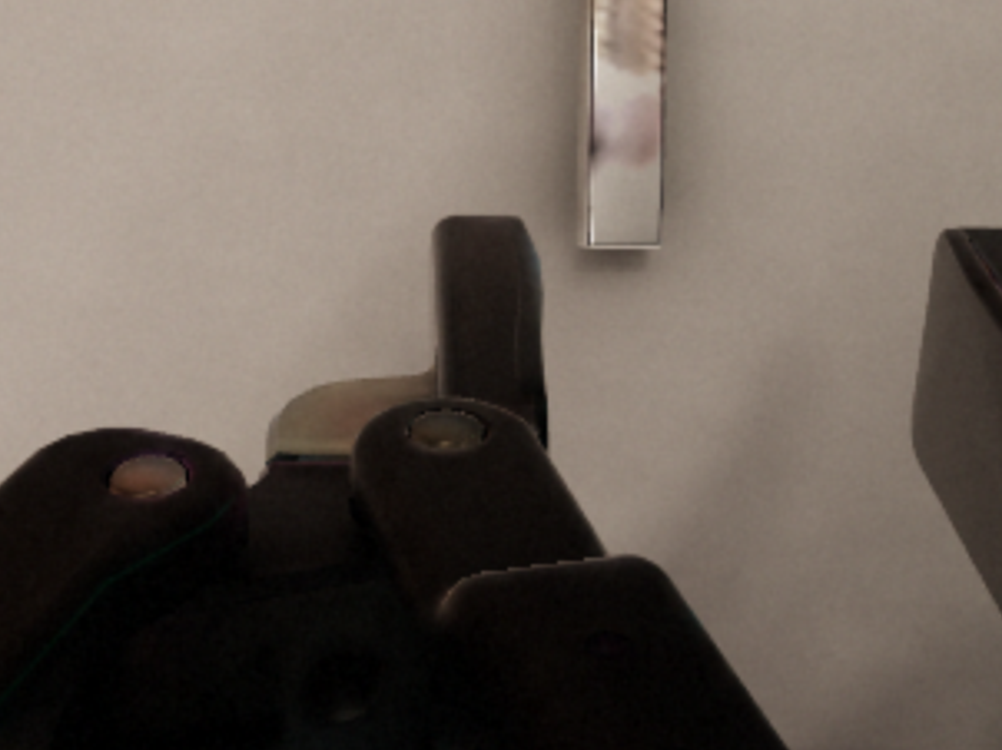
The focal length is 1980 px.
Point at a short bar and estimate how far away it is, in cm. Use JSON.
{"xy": [618, 121], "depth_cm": 23.6}
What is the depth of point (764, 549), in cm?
25.0
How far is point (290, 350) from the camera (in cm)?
24.7
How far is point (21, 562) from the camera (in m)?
0.108
